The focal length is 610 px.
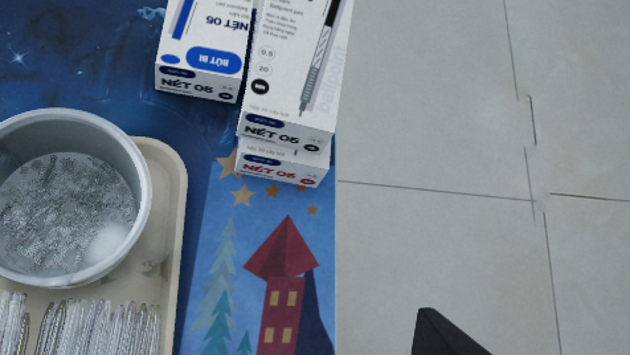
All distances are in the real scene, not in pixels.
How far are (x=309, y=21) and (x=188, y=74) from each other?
0.096m

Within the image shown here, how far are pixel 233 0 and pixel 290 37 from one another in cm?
7.6

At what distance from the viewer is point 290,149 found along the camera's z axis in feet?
1.440

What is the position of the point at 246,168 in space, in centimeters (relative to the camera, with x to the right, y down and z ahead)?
(-5.2, -0.7, 45.4)

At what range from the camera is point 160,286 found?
412mm

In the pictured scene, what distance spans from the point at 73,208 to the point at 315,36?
0.671 ft

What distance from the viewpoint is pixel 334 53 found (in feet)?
1.420

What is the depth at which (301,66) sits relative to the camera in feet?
1.385

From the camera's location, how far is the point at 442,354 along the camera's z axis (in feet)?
0.348

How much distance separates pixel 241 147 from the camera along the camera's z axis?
431 mm

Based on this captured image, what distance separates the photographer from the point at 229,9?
0.470 m

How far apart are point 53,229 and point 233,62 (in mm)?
176

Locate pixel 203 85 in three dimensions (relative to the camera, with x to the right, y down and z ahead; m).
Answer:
(-0.086, -0.070, 0.461)

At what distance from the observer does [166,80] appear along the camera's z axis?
45.7 cm

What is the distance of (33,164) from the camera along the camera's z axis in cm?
40.3

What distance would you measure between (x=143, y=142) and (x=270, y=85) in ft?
0.340

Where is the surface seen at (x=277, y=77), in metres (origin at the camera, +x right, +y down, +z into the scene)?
(-0.026, -0.068, 0.414)

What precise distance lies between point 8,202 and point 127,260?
0.087m
